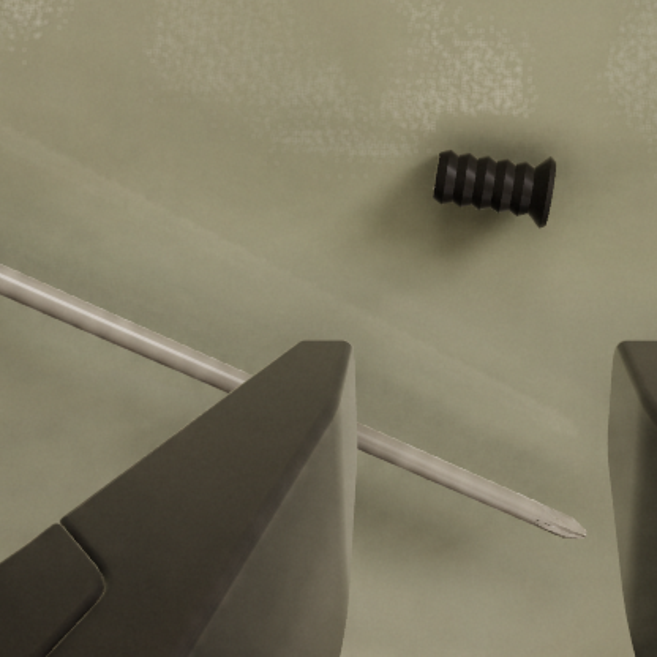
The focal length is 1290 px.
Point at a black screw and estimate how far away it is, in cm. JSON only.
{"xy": [457, 169], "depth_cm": 10.9}
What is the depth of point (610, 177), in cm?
11.4
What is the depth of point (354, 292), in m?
0.125
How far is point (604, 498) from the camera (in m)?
0.149
